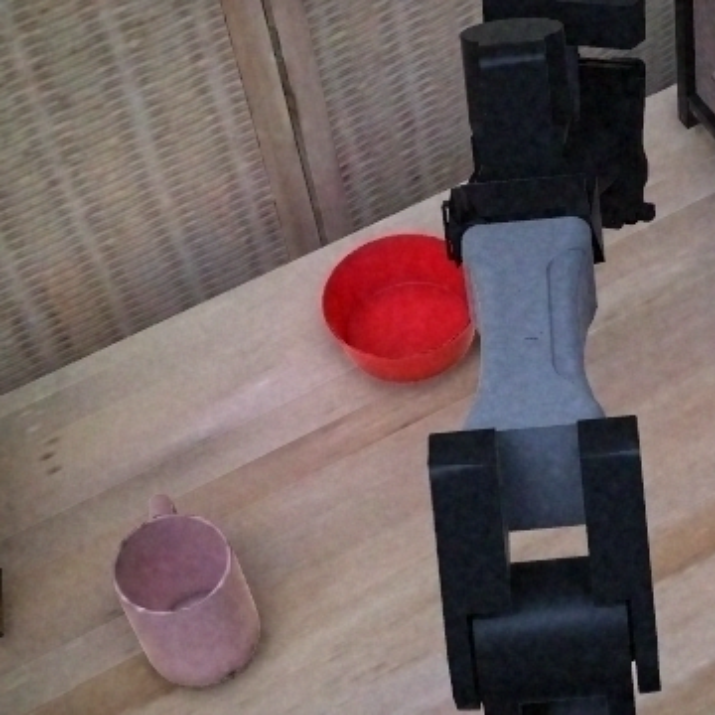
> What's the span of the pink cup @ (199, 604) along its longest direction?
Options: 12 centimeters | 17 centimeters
12 centimeters
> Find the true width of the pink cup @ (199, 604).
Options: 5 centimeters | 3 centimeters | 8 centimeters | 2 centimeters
8 centimeters
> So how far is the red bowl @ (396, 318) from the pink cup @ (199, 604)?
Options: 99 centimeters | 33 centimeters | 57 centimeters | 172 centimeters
33 centimeters
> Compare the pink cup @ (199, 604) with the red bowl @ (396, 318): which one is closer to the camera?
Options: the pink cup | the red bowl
the pink cup
